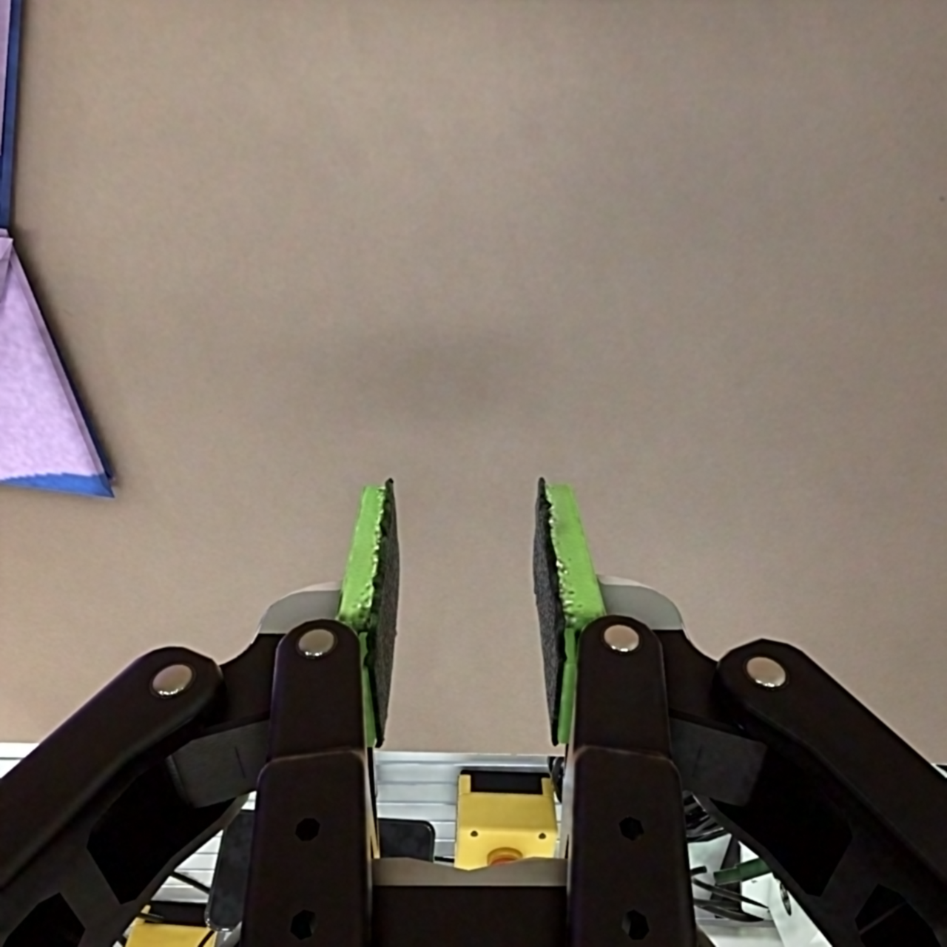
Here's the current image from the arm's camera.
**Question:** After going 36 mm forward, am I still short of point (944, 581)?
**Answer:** yep

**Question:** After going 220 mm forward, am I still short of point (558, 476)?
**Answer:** nope

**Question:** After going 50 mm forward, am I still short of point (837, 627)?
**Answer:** yep

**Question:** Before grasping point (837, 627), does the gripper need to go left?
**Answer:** nope

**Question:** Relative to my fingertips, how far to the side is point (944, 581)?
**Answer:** 184 mm to the right

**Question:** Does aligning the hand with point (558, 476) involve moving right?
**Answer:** yep

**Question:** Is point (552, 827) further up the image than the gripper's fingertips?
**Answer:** nope

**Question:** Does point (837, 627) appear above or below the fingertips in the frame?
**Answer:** below

